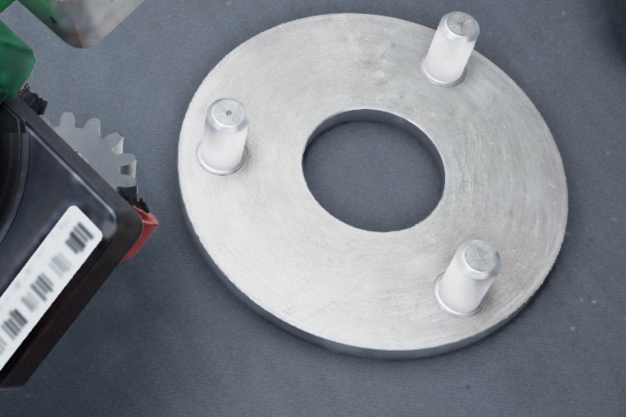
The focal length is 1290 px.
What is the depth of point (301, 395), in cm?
41.1
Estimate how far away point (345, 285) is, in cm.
42.4
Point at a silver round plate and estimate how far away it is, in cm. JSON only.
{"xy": [457, 89], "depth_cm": 47.0}
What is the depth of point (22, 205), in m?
0.278
